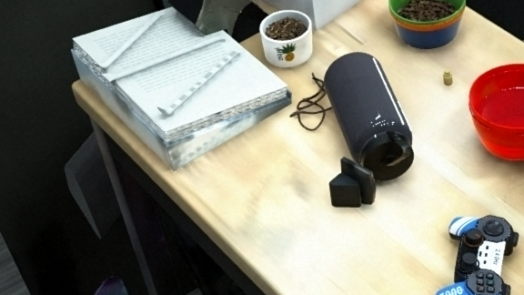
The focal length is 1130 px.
<question>Would the small black block located at (350, 190) go between two walls 0.04 m apart?</question>
<answer>No</answer>
<question>What distance separates the dark water bottle located at (361, 88) from the camera? Round it.</question>
<answer>Maybe 1.6 m.</answer>
<question>Depth of the small black block located at (350, 190) from the viewer? Round it.</question>
<answer>I'd say 1.6 m.</answer>
